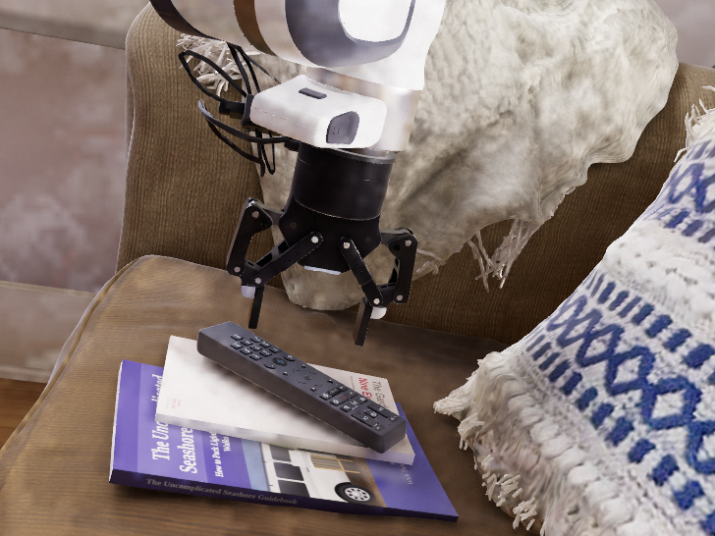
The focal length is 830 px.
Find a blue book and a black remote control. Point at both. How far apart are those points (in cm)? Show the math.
Blue book: pixel (333, 487), depth ≈ 54.9 cm
Black remote control: pixel (239, 343), depth ≈ 64.2 cm
Difference in the image plane ≈ 11.8 cm
Depth difference = 64.2 − 54.9 = 9.3 cm
Straight-line distance = √(difference in the image plane² + depth difference²) = √(11.8² + 9.3²) = 15.0 cm
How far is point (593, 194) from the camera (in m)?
0.913
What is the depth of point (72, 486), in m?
0.516
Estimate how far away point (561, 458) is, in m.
0.538
